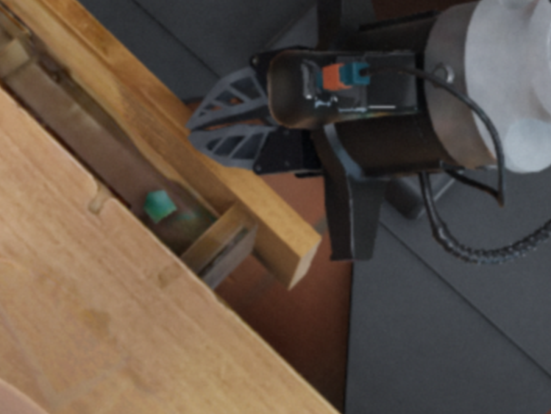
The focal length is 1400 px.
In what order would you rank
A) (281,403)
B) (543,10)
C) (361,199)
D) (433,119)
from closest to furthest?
(543,10)
(433,119)
(361,199)
(281,403)

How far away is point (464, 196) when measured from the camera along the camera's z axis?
4.674ft

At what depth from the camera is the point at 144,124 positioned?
2.798ft

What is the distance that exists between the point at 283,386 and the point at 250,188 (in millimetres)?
123

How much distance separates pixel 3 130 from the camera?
30.21 inches

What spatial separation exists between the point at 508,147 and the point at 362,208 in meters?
0.096

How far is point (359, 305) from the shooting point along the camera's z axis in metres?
1.396

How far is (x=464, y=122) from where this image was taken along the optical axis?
0.611 meters

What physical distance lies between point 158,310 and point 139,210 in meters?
0.141

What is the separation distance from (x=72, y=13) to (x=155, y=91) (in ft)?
0.227

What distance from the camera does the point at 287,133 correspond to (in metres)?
0.689

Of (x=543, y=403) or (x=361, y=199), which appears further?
(x=543, y=403)

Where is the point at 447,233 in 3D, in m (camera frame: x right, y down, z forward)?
(0.079, 0.012, 0.658)

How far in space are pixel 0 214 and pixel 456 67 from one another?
0.913ft

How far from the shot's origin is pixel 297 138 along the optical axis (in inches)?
26.96

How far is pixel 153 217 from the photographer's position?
2.854 ft

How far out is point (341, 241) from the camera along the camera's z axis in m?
0.679

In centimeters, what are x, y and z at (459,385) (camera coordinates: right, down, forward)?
(17.9, 17.3, 138.3)

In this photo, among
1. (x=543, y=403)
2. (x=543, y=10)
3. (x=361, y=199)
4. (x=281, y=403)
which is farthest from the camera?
(x=543, y=403)

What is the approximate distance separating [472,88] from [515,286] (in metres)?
0.832

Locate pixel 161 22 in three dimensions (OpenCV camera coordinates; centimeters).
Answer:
(-11.8, -19.1, 145.0)

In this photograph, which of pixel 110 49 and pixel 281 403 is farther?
pixel 110 49
